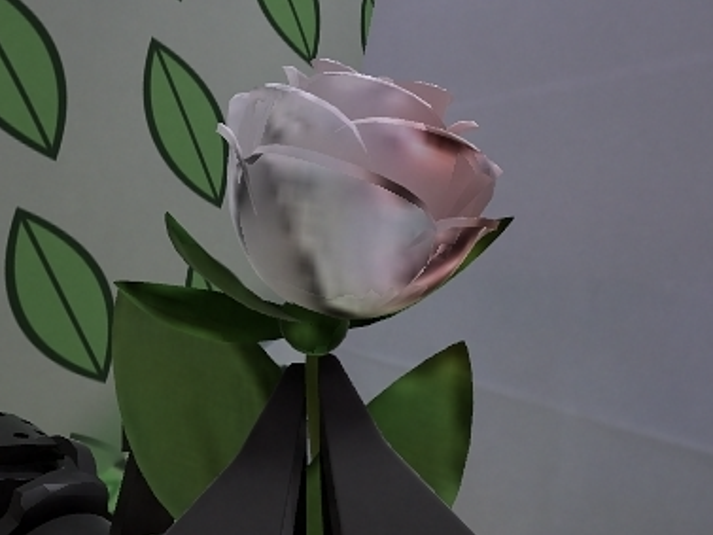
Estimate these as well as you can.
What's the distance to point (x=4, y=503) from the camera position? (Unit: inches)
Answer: 9.0
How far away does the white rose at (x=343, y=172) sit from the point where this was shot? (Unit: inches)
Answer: 3.2
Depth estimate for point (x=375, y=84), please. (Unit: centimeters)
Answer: 8.7
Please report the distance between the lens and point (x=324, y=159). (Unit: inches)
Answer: 3.2
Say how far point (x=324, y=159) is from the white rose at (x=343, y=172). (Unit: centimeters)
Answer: 0.3
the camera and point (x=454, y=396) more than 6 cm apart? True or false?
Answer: True.
